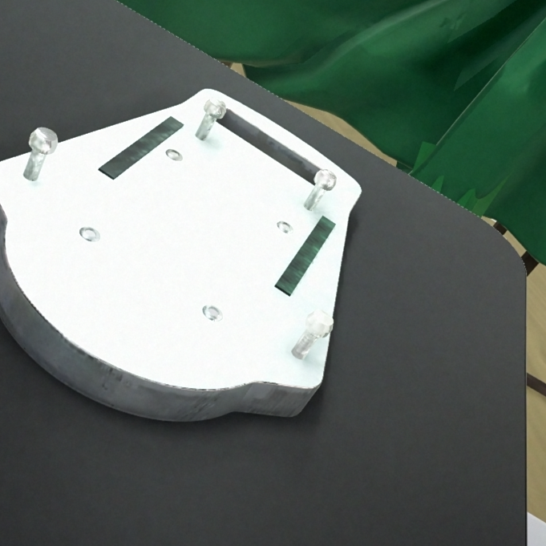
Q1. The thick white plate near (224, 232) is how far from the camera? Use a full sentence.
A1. The distance between the camera and the thick white plate near (224, 232) comes out to 475 mm.

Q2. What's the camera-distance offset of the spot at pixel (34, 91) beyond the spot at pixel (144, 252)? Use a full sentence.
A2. Relative to the camera, the spot at pixel (34, 91) is deeper than the spot at pixel (144, 252) by 102 mm.

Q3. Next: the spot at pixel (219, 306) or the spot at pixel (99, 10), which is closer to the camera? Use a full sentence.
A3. Out of the spot at pixel (219, 306) and the spot at pixel (99, 10), closest to the camera is the spot at pixel (219, 306).

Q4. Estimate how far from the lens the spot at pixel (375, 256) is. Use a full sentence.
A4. The distance between the lens and the spot at pixel (375, 256) is 577 mm.

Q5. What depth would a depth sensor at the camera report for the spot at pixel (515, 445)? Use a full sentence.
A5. Seen from the camera, the spot at pixel (515, 445) lies at a depth of 496 mm.

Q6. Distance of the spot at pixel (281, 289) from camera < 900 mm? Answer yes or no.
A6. Yes.

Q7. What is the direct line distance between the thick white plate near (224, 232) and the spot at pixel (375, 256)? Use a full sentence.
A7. A string stretched from the thick white plate near (224, 232) to the spot at pixel (375, 256) would measure 138 mm.

